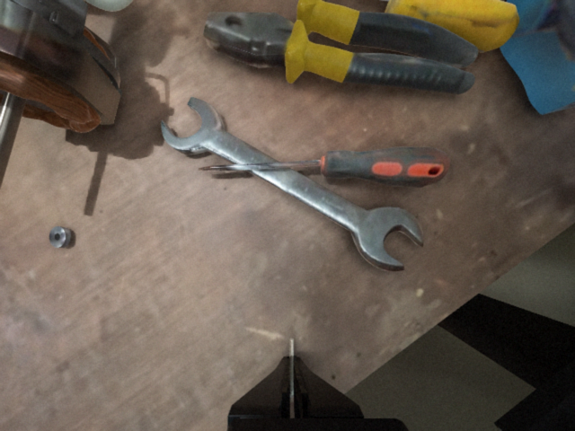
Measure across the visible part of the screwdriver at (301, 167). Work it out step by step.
True span ~ 17.7 cm
Opposite edges: (202, 167), (448, 167)
Span in pixels = 448 - 202 = 246 px
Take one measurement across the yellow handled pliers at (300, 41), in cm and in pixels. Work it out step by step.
True span ~ 22.4 cm
Opposite edges: (203, 35), (477, 53)
Span in pixels = sqrt((477 - 203)**2 + (53 - 35)**2) = 275 px
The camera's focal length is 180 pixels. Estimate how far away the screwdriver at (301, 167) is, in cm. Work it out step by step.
Distance = focal length * true span / span in pixels = 180 * 17.7 / 246 = 13.0 cm
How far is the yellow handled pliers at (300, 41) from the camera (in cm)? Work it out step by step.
Distance = focal length * true span / span in pixels = 180 * 22.4 / 275 = 14.7 cm
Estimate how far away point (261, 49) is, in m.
0.140
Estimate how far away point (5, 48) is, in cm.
8.6
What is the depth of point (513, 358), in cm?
19.6
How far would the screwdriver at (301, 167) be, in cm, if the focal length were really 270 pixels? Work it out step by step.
Distance = focal length * true span / span in pixels = 270 * 17.7 / 246 = 19.4 cm
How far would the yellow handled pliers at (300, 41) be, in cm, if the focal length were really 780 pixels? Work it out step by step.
Distance = focal length * true span / span in pixels = 780 * 22.4 / 275 = 63.5 cm
